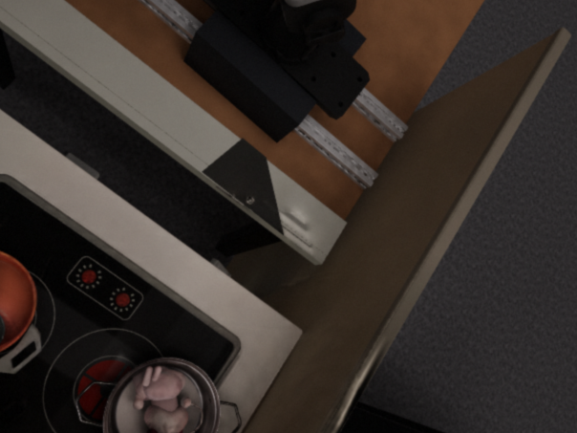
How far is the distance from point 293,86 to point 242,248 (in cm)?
49.8

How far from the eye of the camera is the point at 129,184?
3.690 feet

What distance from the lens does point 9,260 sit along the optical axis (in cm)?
44.2

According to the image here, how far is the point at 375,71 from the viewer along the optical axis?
27.41 inches

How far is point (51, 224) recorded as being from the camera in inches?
18.29

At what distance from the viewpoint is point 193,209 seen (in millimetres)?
1166

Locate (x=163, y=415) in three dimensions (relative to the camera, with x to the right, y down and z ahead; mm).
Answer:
(-106, 169, 451)

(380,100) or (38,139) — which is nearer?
(38,139)

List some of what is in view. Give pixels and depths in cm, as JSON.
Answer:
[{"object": "orange pot", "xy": [10, 275], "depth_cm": 44.5}]

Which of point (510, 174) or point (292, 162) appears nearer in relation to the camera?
point (292, 162)

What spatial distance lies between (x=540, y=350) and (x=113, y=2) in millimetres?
1380

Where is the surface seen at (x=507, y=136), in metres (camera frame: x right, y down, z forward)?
(0.196, -0.072, 0.476)

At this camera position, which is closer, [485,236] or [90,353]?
[90,353]

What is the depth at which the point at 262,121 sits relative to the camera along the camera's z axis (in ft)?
1.989

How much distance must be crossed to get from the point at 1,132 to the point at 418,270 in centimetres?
37.7

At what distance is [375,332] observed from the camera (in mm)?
417

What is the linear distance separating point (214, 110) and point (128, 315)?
0.836 feet

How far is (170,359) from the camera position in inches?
18.03
